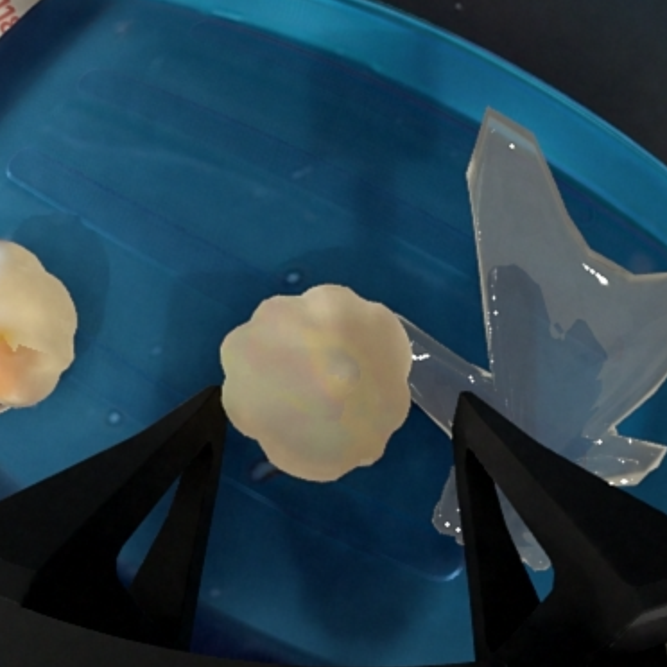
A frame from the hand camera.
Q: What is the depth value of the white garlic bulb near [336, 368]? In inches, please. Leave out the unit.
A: 3.3
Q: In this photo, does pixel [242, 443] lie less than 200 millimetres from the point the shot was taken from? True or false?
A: true
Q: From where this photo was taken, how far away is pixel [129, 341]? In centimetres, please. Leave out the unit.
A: 12.3
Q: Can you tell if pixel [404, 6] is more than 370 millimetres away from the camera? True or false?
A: false
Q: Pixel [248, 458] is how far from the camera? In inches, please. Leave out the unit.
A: 4.7
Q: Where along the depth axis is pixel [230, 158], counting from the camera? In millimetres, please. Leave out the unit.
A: 138
